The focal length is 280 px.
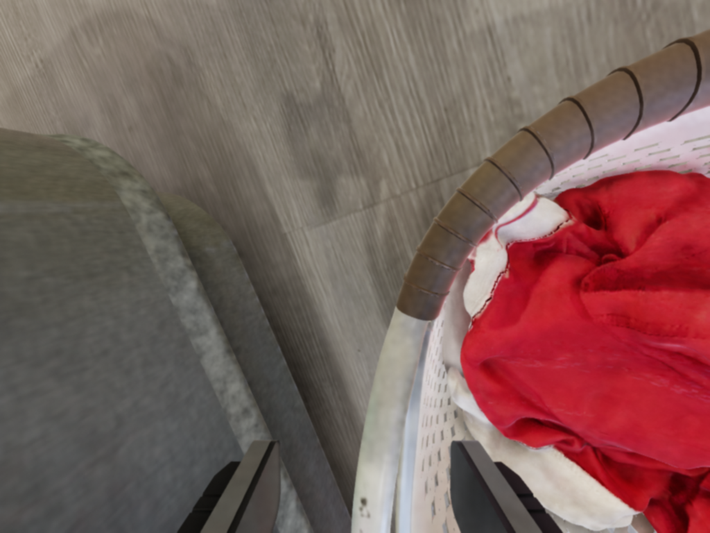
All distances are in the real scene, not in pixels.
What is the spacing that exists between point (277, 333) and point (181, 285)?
14.9 centimetres

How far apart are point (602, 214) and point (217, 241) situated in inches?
8.74

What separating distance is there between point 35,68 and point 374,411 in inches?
18.39

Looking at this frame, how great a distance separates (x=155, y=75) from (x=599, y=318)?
37.0 centimetres

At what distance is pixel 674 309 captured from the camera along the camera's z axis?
10.8 cm

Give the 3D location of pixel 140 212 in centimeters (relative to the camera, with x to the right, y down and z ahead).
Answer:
(-9.8, -2.5, 12.9)

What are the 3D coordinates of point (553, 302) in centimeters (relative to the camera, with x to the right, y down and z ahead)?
(10.0, 1.8, 14.1)

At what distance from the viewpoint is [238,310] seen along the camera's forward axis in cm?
18.6

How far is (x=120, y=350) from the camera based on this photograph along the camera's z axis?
0.104m

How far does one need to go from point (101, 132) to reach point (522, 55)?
1.227 ft

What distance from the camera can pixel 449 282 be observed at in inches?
2.59

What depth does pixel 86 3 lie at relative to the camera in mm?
255

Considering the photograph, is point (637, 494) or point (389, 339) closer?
point (389, 339)

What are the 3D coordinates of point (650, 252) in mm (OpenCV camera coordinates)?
(128, -6, 121)

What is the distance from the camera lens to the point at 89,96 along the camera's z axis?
0.906ft

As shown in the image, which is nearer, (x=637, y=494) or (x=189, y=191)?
(x=637, y=494)

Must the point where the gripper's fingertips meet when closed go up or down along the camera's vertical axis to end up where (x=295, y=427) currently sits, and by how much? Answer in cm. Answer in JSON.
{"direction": "down", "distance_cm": 5.4}

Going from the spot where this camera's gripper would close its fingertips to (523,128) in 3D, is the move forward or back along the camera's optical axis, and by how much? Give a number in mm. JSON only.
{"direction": "back", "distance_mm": 25}

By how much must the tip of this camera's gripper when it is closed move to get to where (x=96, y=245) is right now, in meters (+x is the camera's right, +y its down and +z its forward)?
(-0.103, -0.068, 0.030)

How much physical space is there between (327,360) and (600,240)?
0.709 ft

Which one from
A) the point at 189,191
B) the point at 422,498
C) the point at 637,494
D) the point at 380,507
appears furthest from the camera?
the point at 189,191

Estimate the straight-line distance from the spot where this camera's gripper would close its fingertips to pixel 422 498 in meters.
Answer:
0.078

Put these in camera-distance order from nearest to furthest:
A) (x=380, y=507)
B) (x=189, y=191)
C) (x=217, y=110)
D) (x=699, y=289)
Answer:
(x=380, y=507)
(x=699, y=289)
(x=217, y=110)
(x=189, y=191)

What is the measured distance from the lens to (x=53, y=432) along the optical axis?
0.271 feet

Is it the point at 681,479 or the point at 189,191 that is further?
the point at 189,191

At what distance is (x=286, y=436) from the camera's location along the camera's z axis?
0.620 feet

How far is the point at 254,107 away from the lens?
0.754 ft
